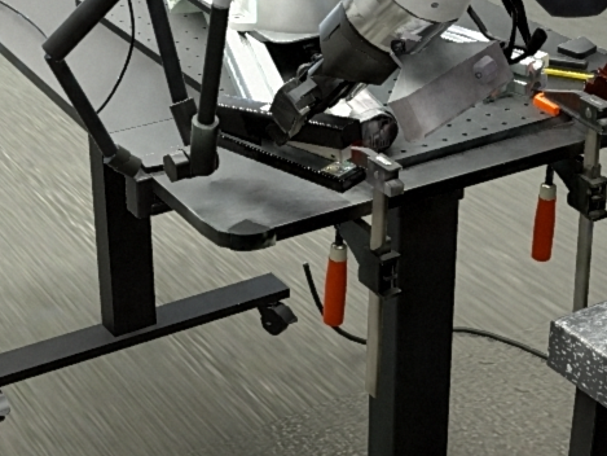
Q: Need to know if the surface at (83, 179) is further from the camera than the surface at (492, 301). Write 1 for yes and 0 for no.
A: 1
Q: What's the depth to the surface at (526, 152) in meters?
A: around 1.39 metres
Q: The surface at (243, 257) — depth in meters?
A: around 2.73 metres
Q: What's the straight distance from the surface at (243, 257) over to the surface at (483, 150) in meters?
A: around 1.38 metres
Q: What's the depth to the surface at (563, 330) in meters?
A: around 0.91 metres
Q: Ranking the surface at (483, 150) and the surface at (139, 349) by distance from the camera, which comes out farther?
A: the surface at (139, 349)
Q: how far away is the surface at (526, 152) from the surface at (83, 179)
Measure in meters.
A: around 1.78 metres
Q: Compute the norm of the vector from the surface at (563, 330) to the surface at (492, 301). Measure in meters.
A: around 1.69 metres
